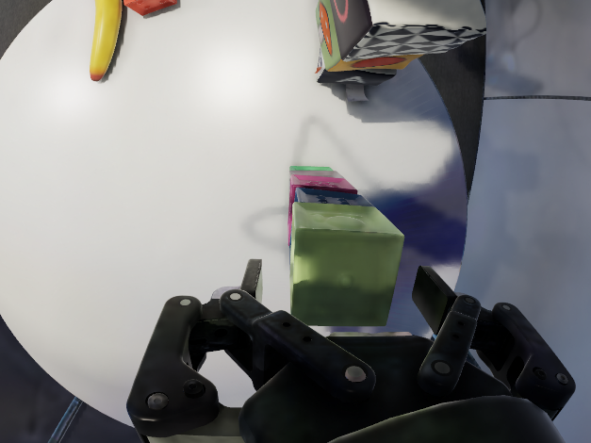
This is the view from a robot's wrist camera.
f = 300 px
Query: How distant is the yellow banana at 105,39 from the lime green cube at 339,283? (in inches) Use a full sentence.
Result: The estimated distance from the yellow banana at 105,39 to the lime green cube at 339,283 is 16.4 inches.
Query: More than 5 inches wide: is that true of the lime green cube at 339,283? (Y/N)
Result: N
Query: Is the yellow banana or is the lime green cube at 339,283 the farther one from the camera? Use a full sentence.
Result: Of the yellow banana and the lime green cube at 339,283, the one with the larger depth is the yellow banana.
